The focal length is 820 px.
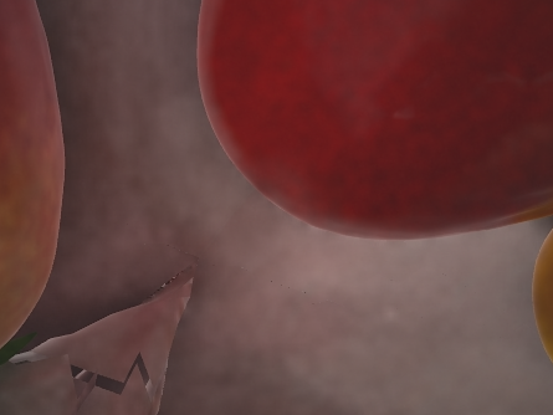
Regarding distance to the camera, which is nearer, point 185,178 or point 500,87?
point 500,87

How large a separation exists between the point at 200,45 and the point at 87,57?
29 millimetres

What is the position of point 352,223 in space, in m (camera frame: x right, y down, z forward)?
(0.006, 0.001, 0.069)

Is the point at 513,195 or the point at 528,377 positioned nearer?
the point at 513,195

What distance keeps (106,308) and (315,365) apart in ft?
0.111

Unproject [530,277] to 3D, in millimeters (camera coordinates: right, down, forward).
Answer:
(36, 10, 119)

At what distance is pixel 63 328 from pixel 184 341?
0.018 m

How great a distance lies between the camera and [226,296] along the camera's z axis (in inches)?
4.48

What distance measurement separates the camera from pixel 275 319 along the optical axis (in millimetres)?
120

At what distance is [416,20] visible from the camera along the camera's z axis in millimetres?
53

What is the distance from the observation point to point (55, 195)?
77 mm

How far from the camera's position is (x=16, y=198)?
2.76 inches

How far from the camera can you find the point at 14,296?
7.4cm

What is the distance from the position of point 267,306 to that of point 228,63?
0.193 ft

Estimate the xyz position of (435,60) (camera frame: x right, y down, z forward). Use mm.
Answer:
(10, -10, 54)

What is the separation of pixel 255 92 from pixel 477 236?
59 millimetres

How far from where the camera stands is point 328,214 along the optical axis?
0.224ft

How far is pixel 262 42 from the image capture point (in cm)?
6.0

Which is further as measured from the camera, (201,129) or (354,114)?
(201,129)

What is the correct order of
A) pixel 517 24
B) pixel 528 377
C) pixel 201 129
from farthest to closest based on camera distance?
pixel 528 377
pixel 201 129
pixel 517 24

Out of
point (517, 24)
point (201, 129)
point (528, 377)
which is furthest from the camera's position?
point (528, 377)

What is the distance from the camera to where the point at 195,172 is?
10.2 centimetres

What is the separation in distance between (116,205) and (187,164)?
0.012m
